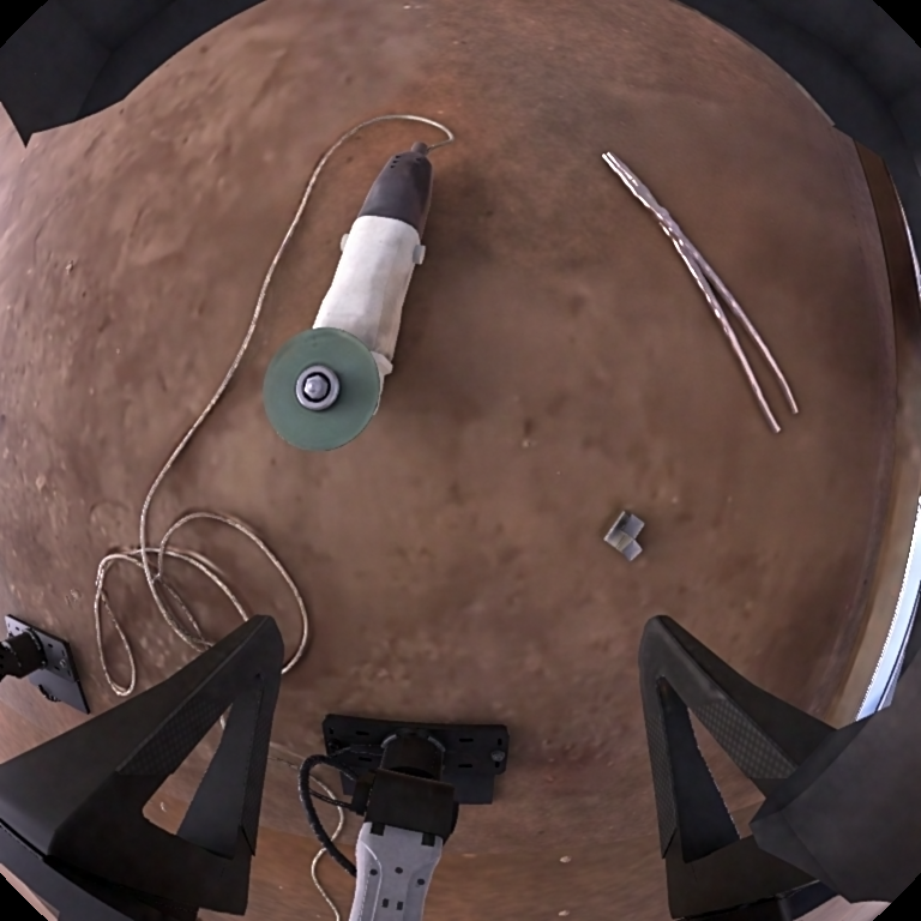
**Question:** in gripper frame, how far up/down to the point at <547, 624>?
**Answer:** 9.5 in down.

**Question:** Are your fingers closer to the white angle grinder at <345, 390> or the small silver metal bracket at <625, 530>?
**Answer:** The white angle grinder.

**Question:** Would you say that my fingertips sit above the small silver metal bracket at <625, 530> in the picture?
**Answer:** No.

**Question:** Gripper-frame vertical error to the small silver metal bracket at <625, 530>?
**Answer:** 5.7 in down.

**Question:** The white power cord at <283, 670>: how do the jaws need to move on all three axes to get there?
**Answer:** 7.4 in to the left, then 11.7 in down, then 6.7 in forward.

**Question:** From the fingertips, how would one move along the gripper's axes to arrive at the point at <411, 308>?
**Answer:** 1.8 in to the left, then 1.2 in up, then 13.2 in forward.

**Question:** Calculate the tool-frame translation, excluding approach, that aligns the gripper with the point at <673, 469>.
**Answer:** 8.2 in to the right, then 4.1 in down.

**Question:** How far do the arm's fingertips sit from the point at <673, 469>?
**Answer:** 14.0 in.

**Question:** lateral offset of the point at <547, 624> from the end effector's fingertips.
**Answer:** 3.3 in to the right.

